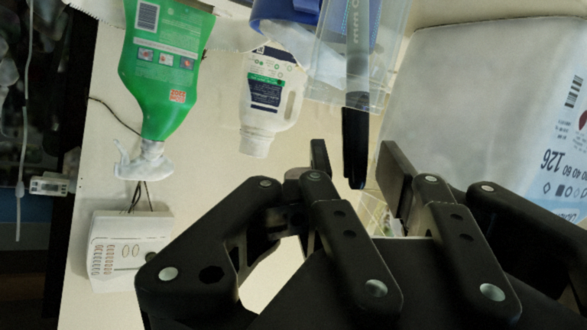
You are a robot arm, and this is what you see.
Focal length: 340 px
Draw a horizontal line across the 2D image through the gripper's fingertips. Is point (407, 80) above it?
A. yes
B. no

A

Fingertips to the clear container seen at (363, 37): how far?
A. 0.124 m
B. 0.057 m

B

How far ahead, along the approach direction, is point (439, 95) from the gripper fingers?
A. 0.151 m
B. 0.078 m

A

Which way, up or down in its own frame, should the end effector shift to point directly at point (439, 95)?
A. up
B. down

B

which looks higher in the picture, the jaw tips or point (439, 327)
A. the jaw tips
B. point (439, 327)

A

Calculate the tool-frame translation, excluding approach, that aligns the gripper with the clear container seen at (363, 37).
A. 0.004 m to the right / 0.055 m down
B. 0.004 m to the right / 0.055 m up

B

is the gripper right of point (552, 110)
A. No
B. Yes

A

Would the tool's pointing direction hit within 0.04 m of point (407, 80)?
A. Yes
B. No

B

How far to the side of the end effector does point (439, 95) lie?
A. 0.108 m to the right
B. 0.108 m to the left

A

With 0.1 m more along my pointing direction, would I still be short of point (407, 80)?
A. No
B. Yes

B

